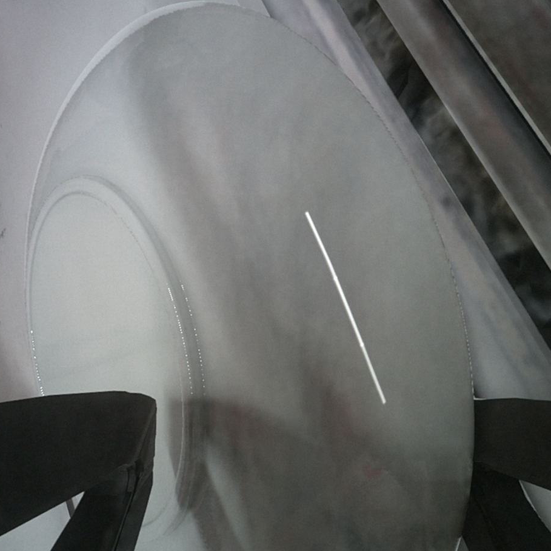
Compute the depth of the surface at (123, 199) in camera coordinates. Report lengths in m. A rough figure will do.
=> 0.08 meters
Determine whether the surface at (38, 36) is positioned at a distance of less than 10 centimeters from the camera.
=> no
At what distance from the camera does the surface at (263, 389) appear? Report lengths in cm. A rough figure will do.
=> 6 centimeters
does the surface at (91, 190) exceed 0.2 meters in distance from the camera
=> no
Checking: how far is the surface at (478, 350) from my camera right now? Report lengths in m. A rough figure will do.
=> 0.09 meters
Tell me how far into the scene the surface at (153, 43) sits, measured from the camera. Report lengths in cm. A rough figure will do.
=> 8 centimeters
